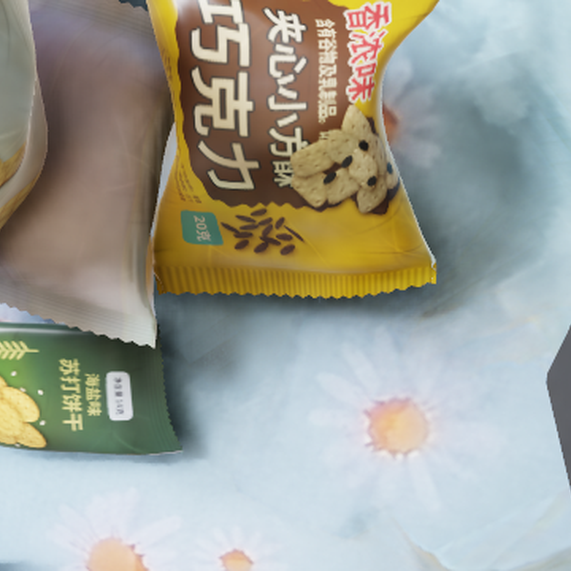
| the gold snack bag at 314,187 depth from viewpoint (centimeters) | 15.2 |
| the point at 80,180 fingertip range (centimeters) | 10.5 |
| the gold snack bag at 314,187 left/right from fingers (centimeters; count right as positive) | 1.2 |
